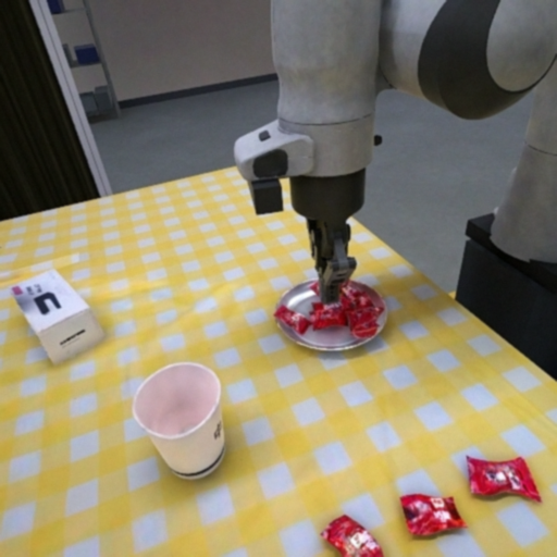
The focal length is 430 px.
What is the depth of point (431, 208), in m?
2.253
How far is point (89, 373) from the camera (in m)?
0.505
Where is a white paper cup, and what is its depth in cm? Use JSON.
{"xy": [175, 398], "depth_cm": 40.5}
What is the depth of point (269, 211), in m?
0.387
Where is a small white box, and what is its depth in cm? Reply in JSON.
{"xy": [42, 293], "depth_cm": 55.4}
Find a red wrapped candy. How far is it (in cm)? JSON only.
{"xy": [316, 317], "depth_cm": 53.3}
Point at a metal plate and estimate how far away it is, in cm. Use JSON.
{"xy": [341, 342], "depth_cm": 50.5}
